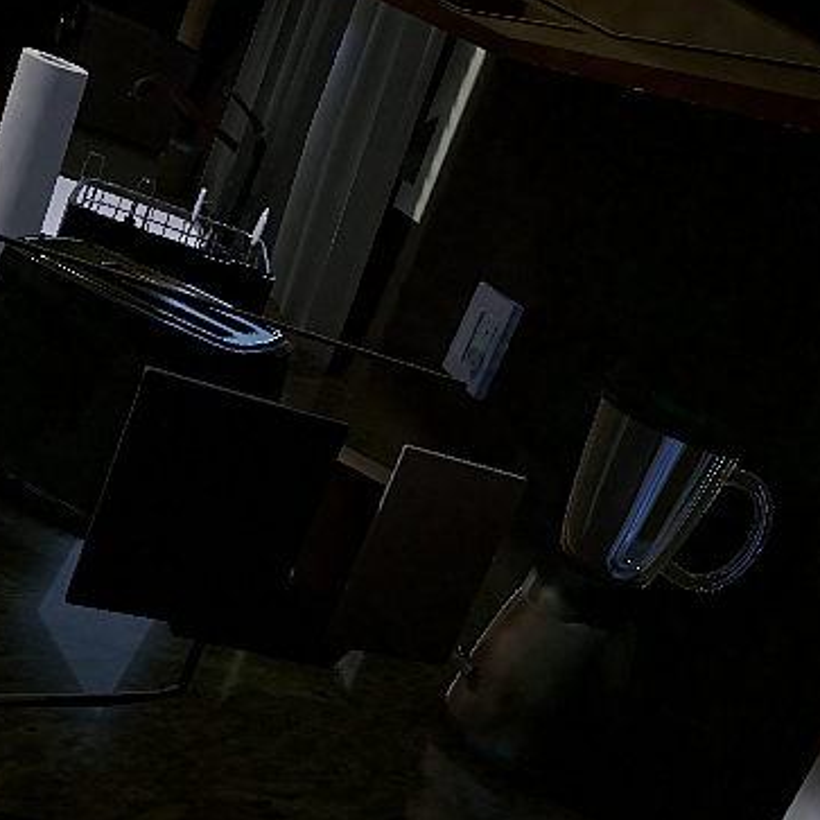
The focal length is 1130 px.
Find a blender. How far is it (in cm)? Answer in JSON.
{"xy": [541, 676], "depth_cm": 79.8}
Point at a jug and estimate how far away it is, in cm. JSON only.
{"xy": [638, 513], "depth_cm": 77.0}
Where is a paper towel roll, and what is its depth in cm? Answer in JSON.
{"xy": [14, 161], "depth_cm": 136.1}
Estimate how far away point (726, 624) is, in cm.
83.3
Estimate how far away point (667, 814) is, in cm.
83.7
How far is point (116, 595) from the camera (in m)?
0.527
